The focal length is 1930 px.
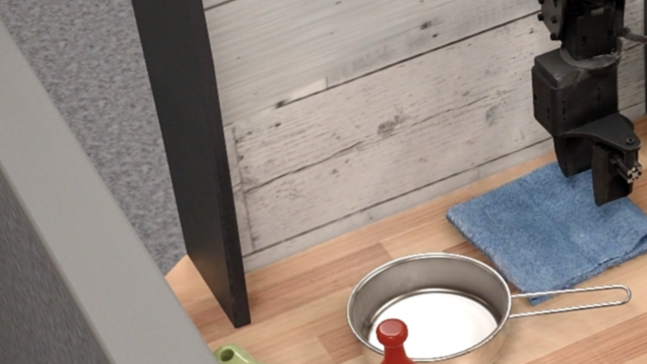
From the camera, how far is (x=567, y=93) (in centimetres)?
118.4

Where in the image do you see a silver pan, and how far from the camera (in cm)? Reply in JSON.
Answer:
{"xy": [447, 327], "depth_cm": 120.5}

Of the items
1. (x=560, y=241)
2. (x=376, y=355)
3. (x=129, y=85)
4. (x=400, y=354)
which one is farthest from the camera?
(x=129, y=85)

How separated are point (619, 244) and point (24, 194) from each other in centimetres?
43.1

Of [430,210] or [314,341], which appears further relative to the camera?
[430,210]

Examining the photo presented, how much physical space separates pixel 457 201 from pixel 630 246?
0.130 m

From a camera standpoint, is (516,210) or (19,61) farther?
(516,210)

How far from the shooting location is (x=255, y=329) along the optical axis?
122.8 cm

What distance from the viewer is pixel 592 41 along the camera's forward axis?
3.861 feet

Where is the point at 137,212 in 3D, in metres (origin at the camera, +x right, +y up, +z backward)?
(-0.221, -0.037, -2.303)

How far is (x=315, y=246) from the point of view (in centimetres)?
128.4

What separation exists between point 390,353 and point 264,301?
0.206 m

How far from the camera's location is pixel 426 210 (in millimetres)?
1300

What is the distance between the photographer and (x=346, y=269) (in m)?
1.263

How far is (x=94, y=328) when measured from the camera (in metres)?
0.893

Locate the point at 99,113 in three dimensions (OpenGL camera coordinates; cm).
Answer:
(-28.5, 8.7, -247.0)

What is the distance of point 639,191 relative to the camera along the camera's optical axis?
128.9 cm

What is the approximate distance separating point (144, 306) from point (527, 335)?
363mm
